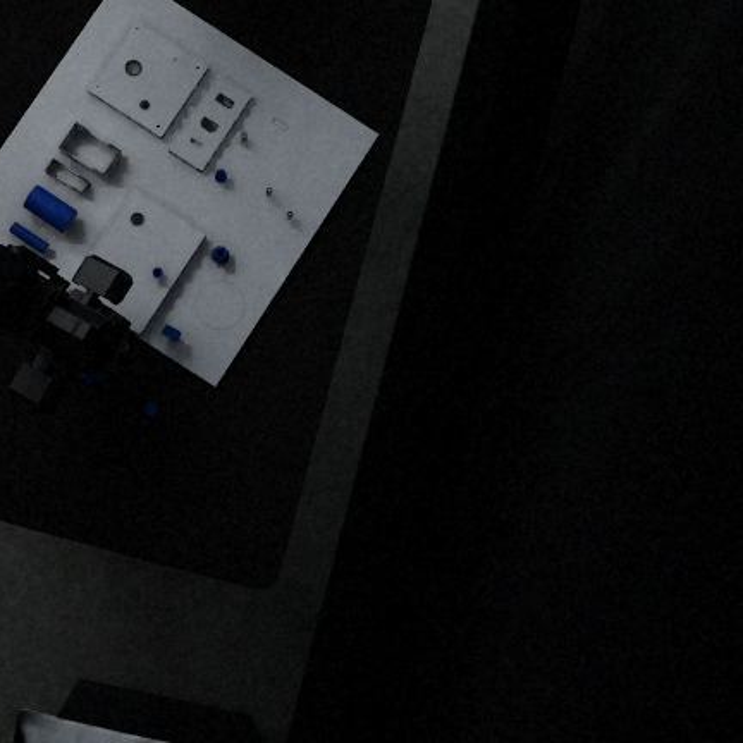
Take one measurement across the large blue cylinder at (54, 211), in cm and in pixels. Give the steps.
True span ≈ 6.2 cm
Edges: (28, 194), (72, 223)
Apparent span = sqrt((72 - 28)^2 + (223 - 194)^2) = 53 px
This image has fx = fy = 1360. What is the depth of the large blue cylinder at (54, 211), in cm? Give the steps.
Depth = focal length * true span / apparent span = 1360 * 6.2 / 53 = 159.1 cm
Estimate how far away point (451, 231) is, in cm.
262.9
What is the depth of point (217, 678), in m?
2.51
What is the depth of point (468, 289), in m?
2.60
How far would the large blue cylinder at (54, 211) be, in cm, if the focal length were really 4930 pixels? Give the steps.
Depth = focal length * true span / apparent span = 4930 * 6.2 / 53 = 576.7 cm
